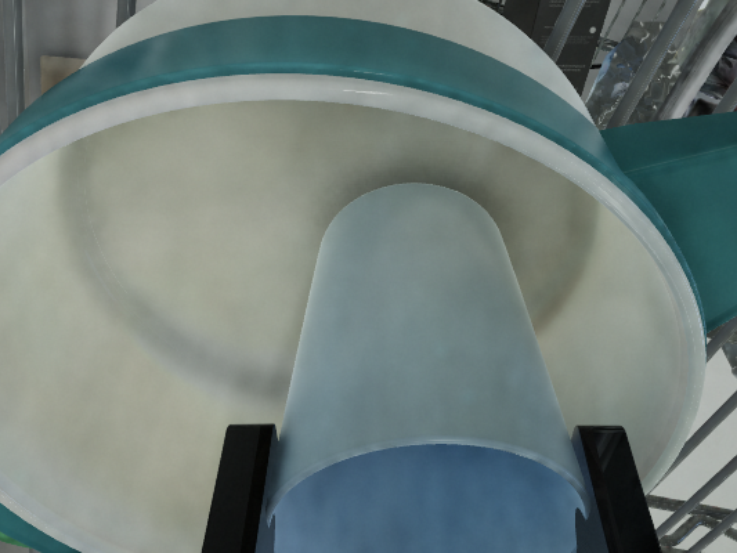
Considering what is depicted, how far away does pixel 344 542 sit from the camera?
122 mm

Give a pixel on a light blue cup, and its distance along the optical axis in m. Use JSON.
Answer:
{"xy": [411, 405], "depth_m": 0.091}

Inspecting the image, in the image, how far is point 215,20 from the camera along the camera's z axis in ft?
0.318

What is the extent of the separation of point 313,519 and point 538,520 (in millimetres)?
38

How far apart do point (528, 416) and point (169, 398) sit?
0.108 metres

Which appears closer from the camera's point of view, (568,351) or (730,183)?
(730,183)

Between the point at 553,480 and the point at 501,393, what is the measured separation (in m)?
0.029

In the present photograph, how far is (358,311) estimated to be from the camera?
0.111 m

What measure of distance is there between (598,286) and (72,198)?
11.6cm

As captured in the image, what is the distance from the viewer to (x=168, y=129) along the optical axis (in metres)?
0.143

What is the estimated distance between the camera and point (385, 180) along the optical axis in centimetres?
15.1

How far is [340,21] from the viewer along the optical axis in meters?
0.087

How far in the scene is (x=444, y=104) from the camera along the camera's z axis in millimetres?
76

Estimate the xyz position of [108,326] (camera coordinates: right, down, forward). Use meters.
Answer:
(-0.062, 0.012, 0.167)

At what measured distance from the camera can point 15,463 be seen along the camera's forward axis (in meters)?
0.131

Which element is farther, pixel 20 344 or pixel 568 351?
pixel 568 351

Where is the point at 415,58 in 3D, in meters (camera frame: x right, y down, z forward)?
(0.006, -0.026, 0.081)

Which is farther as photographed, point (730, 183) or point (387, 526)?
point (387, 526)
